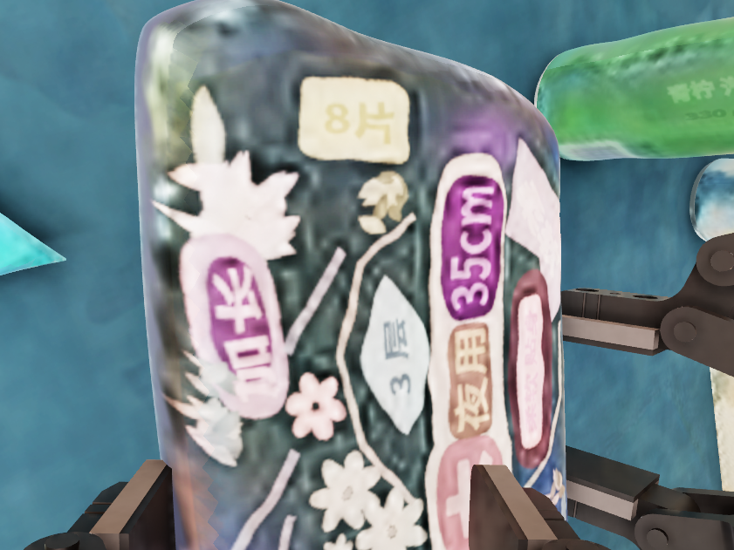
range to the point at (631, 349) (centimetres): 18.0
camera depth of the point at (474, 402) (centimetres): 16.2
the point at (360, 467) depth estimate (centimetres): 14.6
depth reading for the point at (349, 299) (centimetres): 14.2
the point at (425, 526) vs the point at (216, 515) farther: point at (425, 526)
Euclidean the point at (216, 515)–the point at (474, 402) (centimetres): 6.5
the point at (266, 214) z distance from camera (centimetres): 13.2
